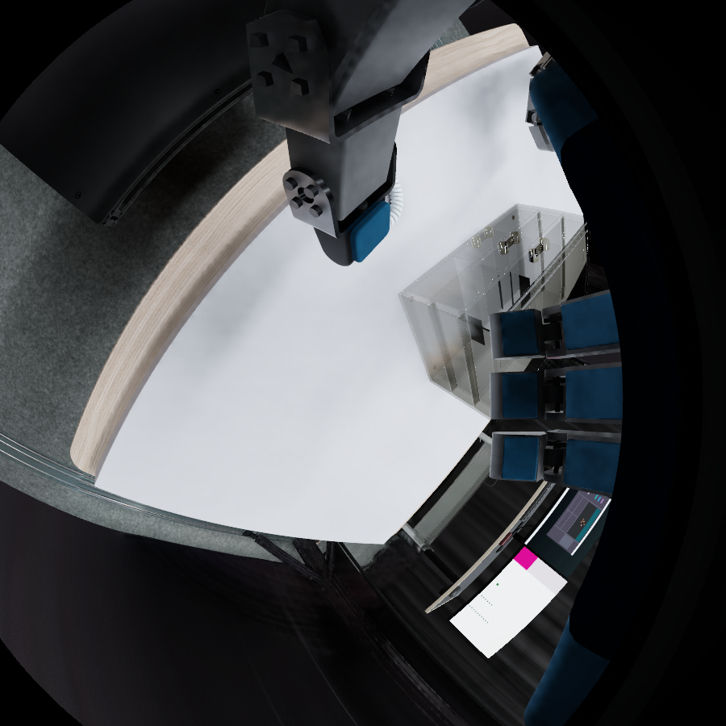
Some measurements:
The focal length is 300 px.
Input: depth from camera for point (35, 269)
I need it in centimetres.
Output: 41.4 cm
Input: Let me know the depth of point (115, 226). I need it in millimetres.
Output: 521 mm
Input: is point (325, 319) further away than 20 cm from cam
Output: Yes
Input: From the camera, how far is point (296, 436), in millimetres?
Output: 280 mm
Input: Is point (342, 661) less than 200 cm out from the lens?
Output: Yes
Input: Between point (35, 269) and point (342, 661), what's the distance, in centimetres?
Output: 192.1 cm
